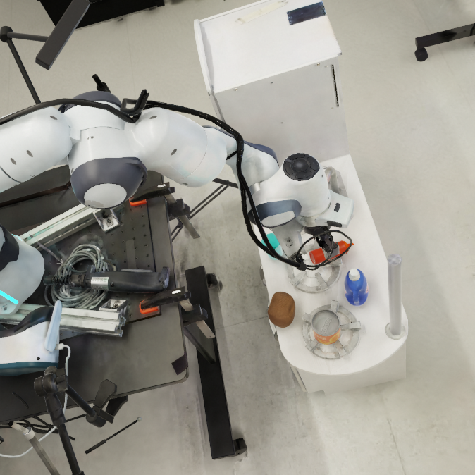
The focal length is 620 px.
**Question:** What depth would a depth sensor at the camera report for the enabling switch @ (124,279)? Answer in a sentence.
**Answer:** The distance from the camera to the enabling switch @ (124,279) is 1.27 metres.

**Question:** Guess how far the blue bottle @ (352,290) is from the lens. Answer in a sentence.
**Answer:** Along the camera's viewing axis, the blue bottle @ (352,290) is 1.42 metres out.

**Question:** What is the Euclidean distance between the enabling switch @ (124,279) and the blue bottle @ (352,290)? Answer in a sentence.
**Answer:** The Euclidean distance from the enabling switch @ (124,279) to the blue bottle @ (352,290) measures 0.52 metres.

**Question:** From this vantage point, how far off is the brown rounded block @ (284,308)? Answer in a sentence.
**Answer:** From the viewpoint of this photo, the brown rounded block @ (284,308) is 1.46 metres away.

**Question:** I'm curious how wide the brown rounded block @ (284,308) is. Answer in a sentence.
**Answer:** The breadth of the brown rounded block @ (284,308) is about 0.06 metres.

